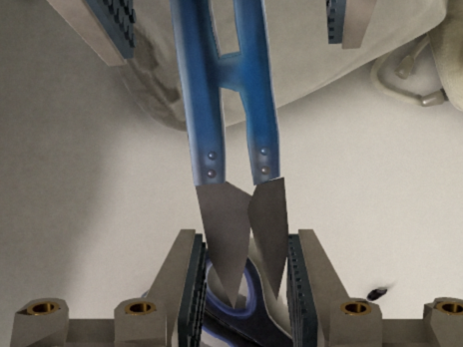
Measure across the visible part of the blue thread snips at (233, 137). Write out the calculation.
Physical size ≈ 2.4 cm
Endpoints: (188, 144), (279, 132)
Size in the image = √((279 - 188)² + (144 - 132)²) = 92 px
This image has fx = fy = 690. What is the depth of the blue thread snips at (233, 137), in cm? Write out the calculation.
Depth = focal length · physical size / size in the image = 690 · 2.4 / 92 = 18.0 cm
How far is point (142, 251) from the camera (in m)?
0.411
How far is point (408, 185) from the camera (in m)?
0.429
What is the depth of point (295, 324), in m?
0.160
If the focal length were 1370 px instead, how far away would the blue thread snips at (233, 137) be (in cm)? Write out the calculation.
Depth = focal length · physical size / size in the image = 1370 · 2.4 / 92 = 35.7 cm
